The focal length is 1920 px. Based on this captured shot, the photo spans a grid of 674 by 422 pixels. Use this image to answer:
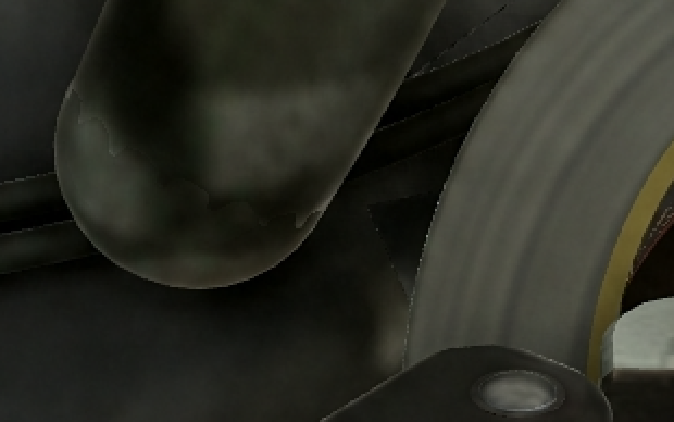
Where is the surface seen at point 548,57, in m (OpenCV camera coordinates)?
(0.019, -0.014, 0.171)

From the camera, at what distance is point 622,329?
0.14 m

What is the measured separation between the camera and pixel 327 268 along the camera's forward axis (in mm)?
223

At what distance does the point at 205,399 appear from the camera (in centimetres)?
22.1

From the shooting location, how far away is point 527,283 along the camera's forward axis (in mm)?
167

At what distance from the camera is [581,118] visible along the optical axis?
169mm

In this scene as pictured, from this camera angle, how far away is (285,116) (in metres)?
0.19

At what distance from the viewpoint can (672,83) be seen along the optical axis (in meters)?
0.17

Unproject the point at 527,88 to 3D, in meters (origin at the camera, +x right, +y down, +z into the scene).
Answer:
(0.017, -0.011, 0.170)

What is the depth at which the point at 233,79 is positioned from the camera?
189mm

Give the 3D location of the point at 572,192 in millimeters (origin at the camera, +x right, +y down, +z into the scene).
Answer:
(21, -2, 168)

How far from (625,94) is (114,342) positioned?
78 mm

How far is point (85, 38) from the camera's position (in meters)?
0.23
